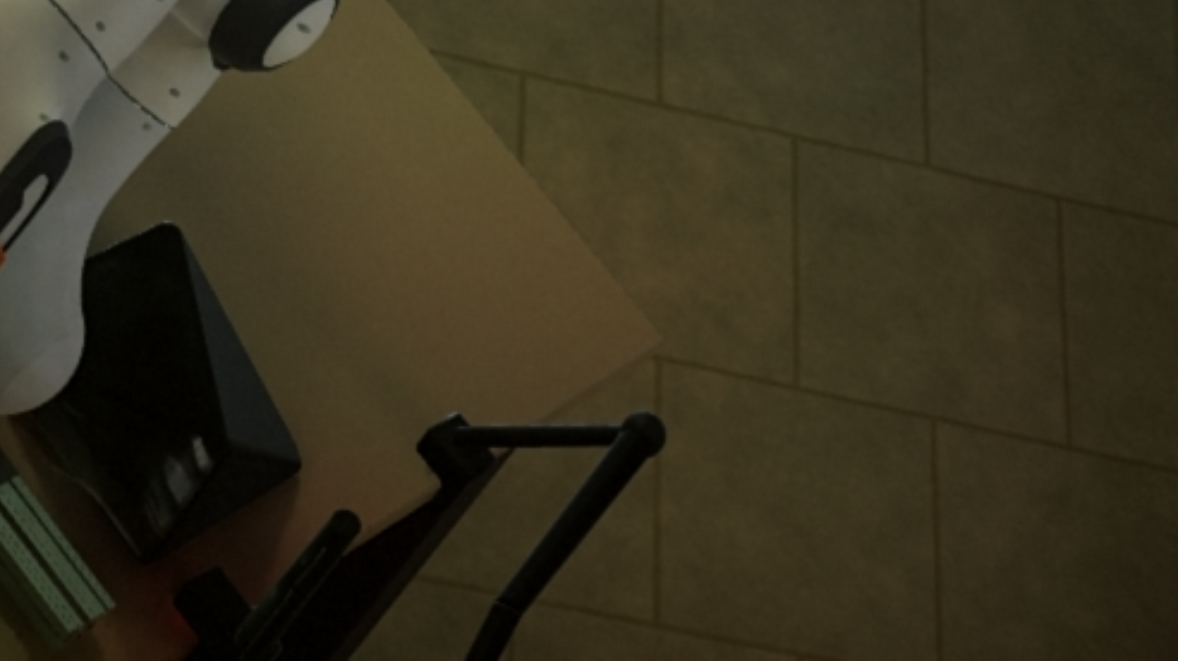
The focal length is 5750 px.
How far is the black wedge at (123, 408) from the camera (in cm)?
457.8
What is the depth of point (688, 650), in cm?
562.8
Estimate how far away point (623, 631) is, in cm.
561.3
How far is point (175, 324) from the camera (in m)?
4.483
